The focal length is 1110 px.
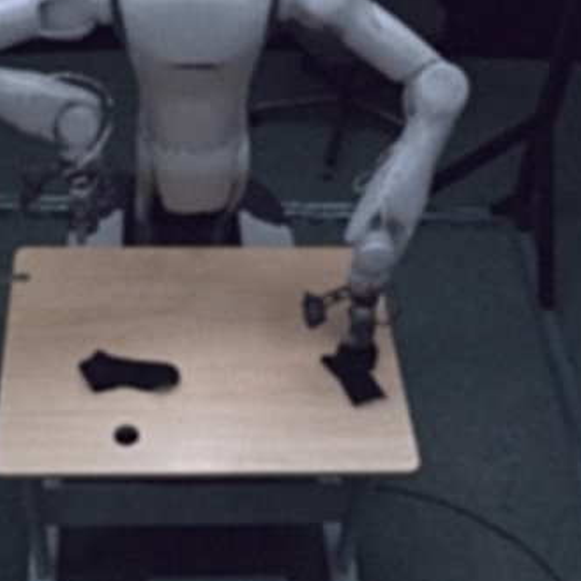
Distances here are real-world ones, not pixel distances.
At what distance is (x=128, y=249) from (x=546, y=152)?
1.396m

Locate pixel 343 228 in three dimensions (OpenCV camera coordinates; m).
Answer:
(0.164, -0.194, 3.507)

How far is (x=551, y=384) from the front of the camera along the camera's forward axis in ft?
10.287

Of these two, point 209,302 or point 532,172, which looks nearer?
point 209,302

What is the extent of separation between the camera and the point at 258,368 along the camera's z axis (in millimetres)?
2250

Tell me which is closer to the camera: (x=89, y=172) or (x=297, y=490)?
(x=89, y=172)

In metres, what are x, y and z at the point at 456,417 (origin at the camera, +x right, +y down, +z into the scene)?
(0.434, 0.333, 3.024)

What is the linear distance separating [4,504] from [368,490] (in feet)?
3.038

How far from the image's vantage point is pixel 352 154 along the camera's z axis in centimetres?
376.9

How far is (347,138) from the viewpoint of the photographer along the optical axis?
3.828 m

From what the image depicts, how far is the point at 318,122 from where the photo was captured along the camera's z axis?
3879mm

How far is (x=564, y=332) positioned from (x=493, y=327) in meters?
0.199

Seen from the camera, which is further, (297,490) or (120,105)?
(120,105)

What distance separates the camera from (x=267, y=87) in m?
4.004

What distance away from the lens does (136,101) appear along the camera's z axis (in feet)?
12.755

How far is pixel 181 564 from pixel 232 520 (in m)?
0.259

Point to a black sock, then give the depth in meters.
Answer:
(341, 364), 2.264 meters

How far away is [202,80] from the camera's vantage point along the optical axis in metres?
2.094
